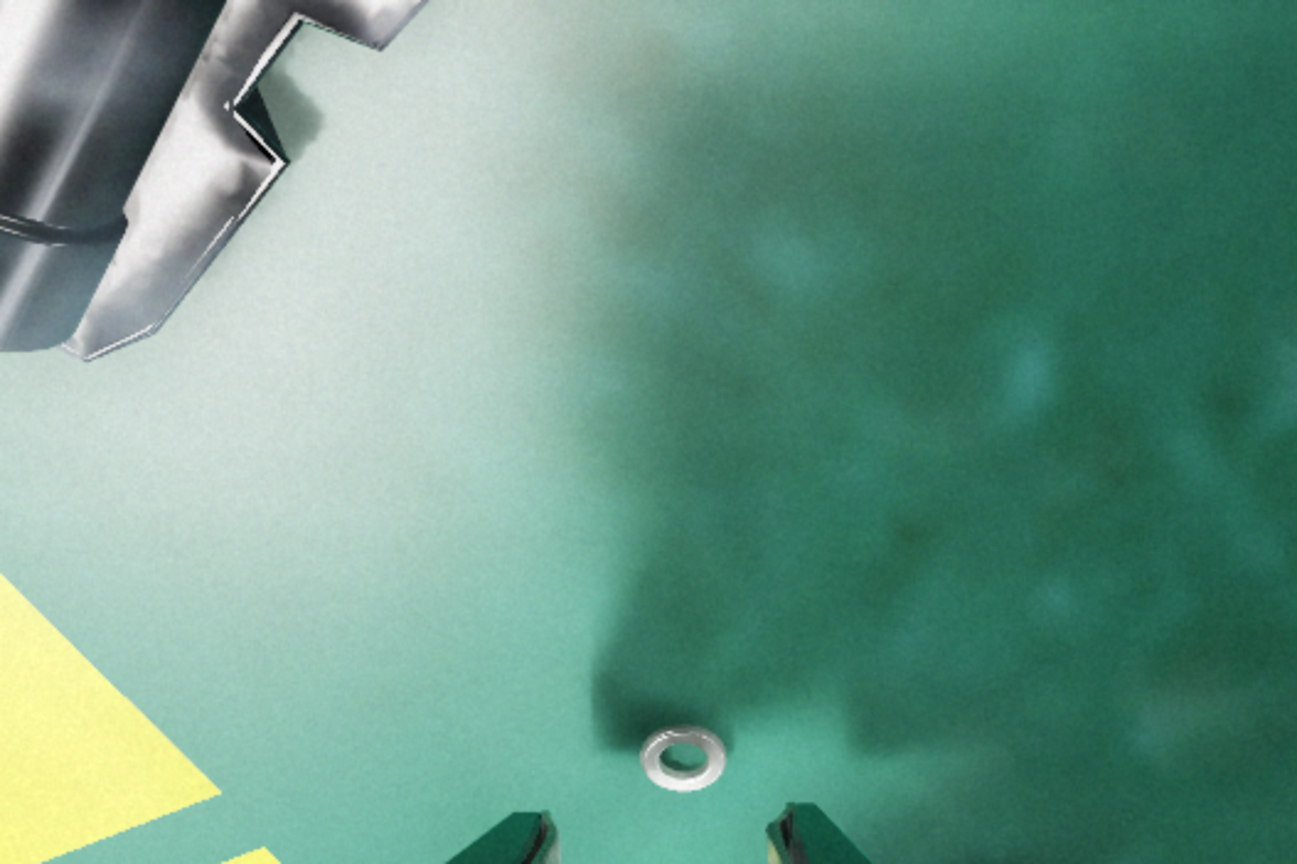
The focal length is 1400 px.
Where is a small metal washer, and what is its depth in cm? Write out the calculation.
Pixel: (702, 734)
Opposite edges: (639, 756), (726, 756)
Apparent size = 726 − 639 = 87 px
Actual size ≈ 1.1 cm
Depth = focal length × actual size / apparent size = 1400 × 1.1 / 87 = 17.7 cm
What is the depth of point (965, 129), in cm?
12.6
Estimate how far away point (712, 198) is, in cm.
13.0
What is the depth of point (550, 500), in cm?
15.1
